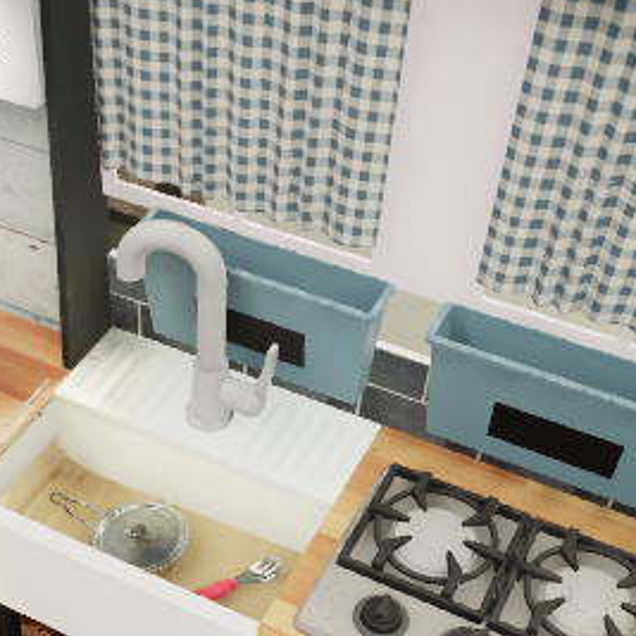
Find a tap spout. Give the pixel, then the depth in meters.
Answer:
(215, 296), 1.010 meters

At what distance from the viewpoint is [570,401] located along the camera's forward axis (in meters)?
0.954

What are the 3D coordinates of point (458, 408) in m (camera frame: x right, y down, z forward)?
(0.124, 0.083, 1.020)

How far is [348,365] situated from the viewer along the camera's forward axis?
1.045 metres

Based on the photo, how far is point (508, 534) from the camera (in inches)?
40.18

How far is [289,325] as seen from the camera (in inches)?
41.04

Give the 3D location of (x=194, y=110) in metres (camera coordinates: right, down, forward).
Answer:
(-0.109, -0.175, 0.988)

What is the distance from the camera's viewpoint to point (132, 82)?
99.2 cm

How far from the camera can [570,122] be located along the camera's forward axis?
2.816 ft

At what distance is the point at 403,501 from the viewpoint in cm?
104.1

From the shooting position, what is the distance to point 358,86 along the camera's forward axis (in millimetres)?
904
